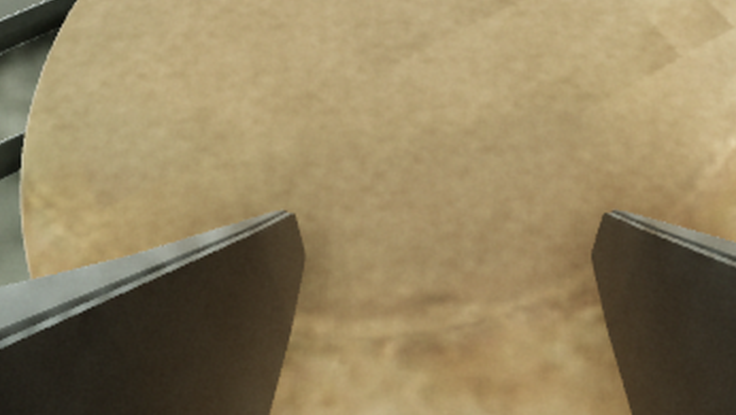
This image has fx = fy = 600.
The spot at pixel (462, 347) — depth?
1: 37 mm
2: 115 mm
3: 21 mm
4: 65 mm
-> 2
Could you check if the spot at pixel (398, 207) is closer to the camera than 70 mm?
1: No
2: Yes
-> 1
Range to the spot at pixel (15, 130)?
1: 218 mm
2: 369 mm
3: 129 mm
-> 1
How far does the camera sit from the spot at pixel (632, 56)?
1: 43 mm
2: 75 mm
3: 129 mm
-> 3
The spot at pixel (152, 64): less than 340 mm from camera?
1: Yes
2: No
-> 1
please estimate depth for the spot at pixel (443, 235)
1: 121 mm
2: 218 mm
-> 1
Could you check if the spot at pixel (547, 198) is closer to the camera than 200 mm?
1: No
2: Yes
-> 2
